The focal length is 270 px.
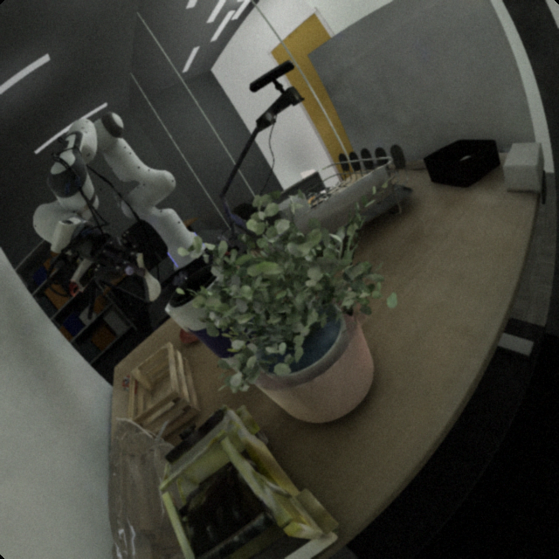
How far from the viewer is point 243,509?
122 millimetres

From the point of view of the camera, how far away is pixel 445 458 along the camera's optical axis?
0.656 metres

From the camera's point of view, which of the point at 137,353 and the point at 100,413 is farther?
the point at 137,353

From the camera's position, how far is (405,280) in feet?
1.241

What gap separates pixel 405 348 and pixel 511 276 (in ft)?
0.585

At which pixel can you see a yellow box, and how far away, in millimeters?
(249, 524), 106 millimeters

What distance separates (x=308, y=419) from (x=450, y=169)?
1.944 ft

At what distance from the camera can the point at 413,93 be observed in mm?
644

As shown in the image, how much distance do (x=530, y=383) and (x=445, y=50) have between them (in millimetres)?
1153

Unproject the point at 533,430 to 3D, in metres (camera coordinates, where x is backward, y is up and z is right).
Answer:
(-0.517, -0.509, 0.858)

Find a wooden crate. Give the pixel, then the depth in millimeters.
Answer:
[178, 408], 355 millimeters

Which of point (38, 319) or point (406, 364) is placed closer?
point (406, 364)

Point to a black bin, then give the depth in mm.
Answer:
(466, 174), 469 mm

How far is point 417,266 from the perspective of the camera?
0.387 metres

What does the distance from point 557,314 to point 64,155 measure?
5.379ft

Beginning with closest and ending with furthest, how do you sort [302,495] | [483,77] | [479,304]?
[302,495], [479,304], [483,77]

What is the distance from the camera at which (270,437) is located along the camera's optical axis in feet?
0.922

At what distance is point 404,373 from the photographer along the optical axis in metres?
0.261

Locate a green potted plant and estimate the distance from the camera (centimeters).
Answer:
(318, 336), 25.8 centimeters

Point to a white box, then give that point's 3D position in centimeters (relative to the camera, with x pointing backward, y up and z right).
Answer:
[527,169], at (-32.1, 20.6, 46.4)

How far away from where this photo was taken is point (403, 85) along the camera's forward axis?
64.9cm

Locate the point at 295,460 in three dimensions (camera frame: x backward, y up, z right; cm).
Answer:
(-24.0, -19.1, 1.7)
